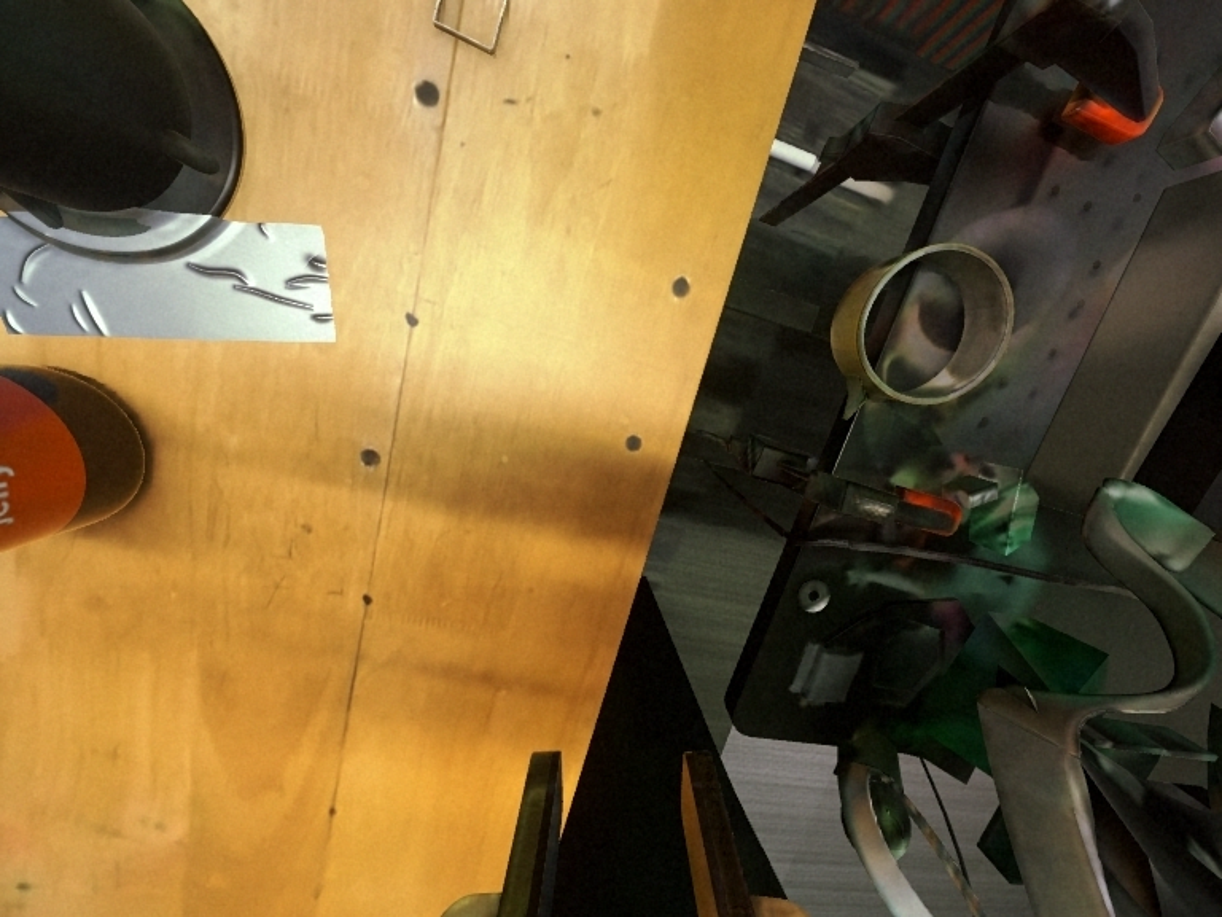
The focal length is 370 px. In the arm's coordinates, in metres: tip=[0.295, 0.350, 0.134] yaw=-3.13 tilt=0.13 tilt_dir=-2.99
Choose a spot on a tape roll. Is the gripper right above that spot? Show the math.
Tape roll: pixel (982, 352)
Going straight down, the gripper lands at: (589, 559)
Gap right in the image ≈ 0.222 m
Gap up in the image ≈ 0.112 m
Image right, in the arm's axes = (cos(yaw), sin(yaw)) = (cos(-3.13), sin(-3.13)) = (-1.000, -0.012)
Image up, in the arm's axes = (-sin(yaw), cos(yaw)) = (0.012, -1.000)
Move = gap right * image right + gap up * image up = 0.222 * (-1.000, -0.012) + 0.112 * (0.012, -1.000) = (-0.221, -0.115) m
Goal = tip + move = (0.295, 0.350) + (-0.221, -0.115) = (0.074, 0.235) m
Distance to move = sqrt((-0.221)^2 + (-0.115)^2) = 0.249 m
Lined up (within 0.02 m)? 0.249 >= 0.02, so no
